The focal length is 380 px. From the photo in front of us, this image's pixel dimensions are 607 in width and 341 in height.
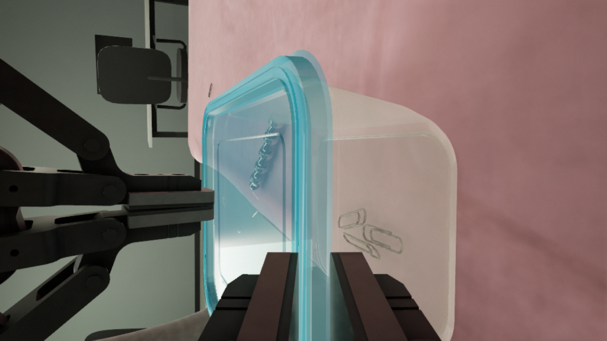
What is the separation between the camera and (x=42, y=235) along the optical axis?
0.441 feet

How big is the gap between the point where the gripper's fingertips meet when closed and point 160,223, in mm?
105

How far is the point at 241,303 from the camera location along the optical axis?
6.6 centimetres

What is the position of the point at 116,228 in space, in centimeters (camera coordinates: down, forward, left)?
(2.3, 15.2, 7.5)

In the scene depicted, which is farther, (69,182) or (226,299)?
(69,182)

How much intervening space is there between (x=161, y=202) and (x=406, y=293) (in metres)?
0.122

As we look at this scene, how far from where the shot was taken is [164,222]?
6.41 inches

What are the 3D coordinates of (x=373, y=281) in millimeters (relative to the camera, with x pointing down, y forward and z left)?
(19, 66, -12)

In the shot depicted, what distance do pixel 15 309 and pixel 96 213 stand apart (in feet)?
0.149

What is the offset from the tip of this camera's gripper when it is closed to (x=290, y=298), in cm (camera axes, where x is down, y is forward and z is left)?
(-0.9, -1.9, 0.4)

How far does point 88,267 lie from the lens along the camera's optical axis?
147 millimetres

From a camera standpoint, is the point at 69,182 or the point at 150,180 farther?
the point at 150,180

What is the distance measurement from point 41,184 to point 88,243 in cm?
2.9

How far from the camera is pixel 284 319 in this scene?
5.3cm

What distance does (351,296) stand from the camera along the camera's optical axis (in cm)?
6.0

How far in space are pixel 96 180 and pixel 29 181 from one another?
2.1 centimetres

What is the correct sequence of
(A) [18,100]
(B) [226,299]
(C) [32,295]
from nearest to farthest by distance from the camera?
(B) [226,299] < (A) [18,100] < (C) [32,295]

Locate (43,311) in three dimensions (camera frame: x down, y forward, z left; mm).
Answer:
(52, 140, 96)

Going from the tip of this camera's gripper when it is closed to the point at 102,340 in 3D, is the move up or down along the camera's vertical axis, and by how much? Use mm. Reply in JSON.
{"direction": "down", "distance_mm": 130}

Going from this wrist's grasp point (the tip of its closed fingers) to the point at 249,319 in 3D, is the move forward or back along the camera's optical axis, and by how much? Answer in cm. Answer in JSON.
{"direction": "back", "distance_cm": 2.6}

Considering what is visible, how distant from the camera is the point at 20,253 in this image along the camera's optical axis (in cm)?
13.1

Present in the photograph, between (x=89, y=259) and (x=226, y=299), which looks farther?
(x=89, y=259)

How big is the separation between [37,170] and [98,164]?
0.067 feet

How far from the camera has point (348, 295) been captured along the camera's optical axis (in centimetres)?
6.1

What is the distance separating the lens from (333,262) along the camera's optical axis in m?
0.076

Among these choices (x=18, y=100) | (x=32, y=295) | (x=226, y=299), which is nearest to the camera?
(x=226, y=299)

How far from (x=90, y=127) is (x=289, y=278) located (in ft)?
0.381
